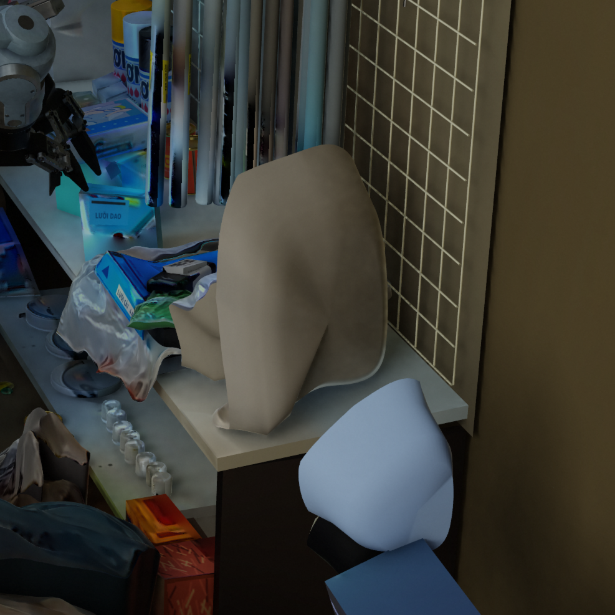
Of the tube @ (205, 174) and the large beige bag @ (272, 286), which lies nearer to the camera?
large beige bag
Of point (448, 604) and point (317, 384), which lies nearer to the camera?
point (448, 604)
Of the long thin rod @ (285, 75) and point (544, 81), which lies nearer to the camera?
point (544, 81)
